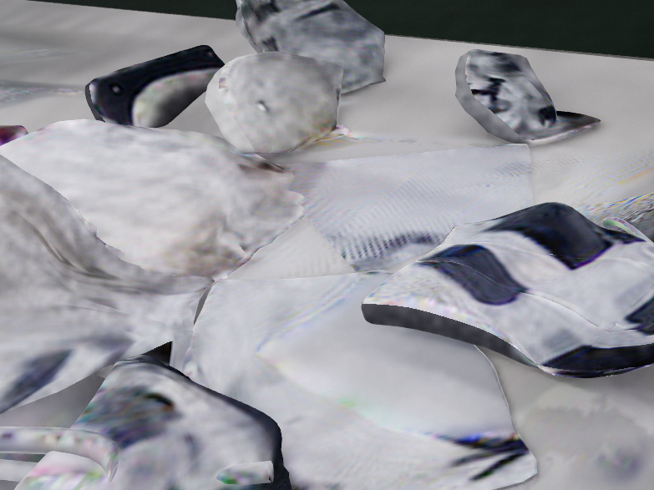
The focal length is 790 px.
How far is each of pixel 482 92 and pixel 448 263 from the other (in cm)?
45.1

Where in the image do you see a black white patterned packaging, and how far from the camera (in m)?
[564, 277], 0.876 m

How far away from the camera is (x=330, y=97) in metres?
1.47

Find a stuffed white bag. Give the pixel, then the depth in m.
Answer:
[257, 114], 1.372 m

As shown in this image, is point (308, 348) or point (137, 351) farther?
point (308, 348)

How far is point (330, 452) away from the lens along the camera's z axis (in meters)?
0.85

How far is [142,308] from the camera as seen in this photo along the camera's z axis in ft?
3.39

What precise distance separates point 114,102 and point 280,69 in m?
0.33

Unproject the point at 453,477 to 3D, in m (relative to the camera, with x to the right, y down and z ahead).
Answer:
(0.126, 0.231, 0.790)

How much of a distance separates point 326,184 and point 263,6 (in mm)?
536

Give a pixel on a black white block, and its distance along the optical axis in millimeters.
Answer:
[136,103], 1529 millimeters

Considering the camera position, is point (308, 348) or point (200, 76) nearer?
point (308, 348)

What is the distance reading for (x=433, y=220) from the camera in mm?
1153

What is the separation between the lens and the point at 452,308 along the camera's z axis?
2.845 ft

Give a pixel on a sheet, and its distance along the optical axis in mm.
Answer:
[418,197], 1214 mm

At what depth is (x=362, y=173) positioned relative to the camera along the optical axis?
4.313ft

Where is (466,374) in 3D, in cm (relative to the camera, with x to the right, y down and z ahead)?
(15.8, 14.7, 89.5)

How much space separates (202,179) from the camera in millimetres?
1280

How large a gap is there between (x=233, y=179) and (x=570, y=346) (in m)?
0.65

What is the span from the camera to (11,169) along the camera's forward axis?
1.14m

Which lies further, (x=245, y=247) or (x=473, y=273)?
(x=245, y=247)
